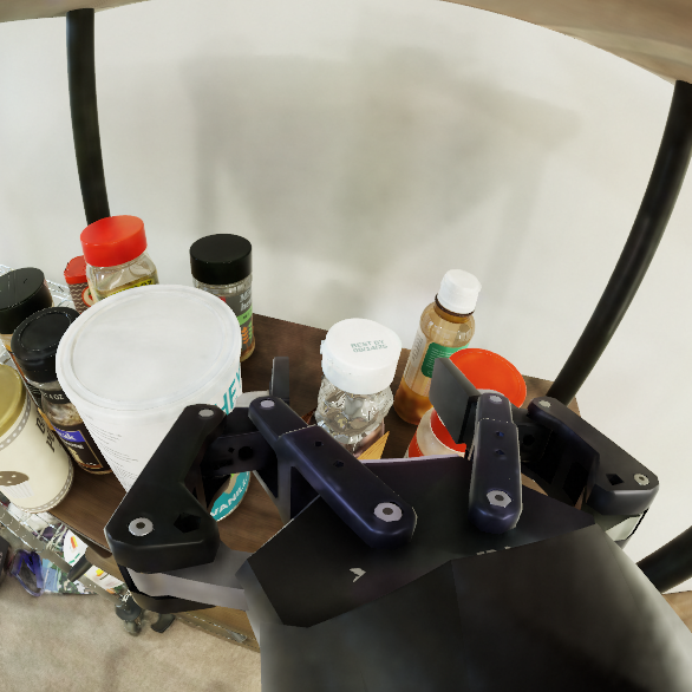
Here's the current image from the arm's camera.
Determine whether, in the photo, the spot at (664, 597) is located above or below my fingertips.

In the photo, the spot at (664, 597) is below the fingertips.

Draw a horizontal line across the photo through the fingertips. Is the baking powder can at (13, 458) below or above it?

The baking powder can at (13, 458) appears below the fingertips in the photo.

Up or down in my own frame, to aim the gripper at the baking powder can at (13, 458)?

You'd move down.

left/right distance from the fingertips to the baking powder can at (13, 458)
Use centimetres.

Looks like 22 cm to the left.

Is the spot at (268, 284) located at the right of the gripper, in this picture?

no

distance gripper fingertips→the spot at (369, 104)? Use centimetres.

I'd put it at 33 cm.

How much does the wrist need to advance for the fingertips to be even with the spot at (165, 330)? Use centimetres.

I'd say 4 cm.

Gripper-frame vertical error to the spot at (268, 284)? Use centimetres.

It's 4 cm down.

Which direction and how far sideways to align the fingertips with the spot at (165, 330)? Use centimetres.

Something like 10 cm to the left.

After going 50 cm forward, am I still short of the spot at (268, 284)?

no

